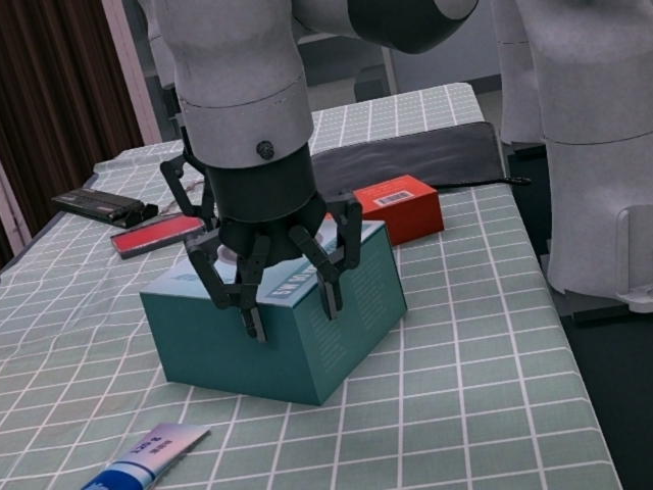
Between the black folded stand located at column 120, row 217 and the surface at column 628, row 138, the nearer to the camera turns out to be the surface at column 628, row 138.
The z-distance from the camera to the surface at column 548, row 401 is 27.3 in.
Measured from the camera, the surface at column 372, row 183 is 49.3 in away.
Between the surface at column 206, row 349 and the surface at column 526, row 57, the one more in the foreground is the surface at column 206, row 349.
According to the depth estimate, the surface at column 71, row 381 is 35.8 in from the camera.
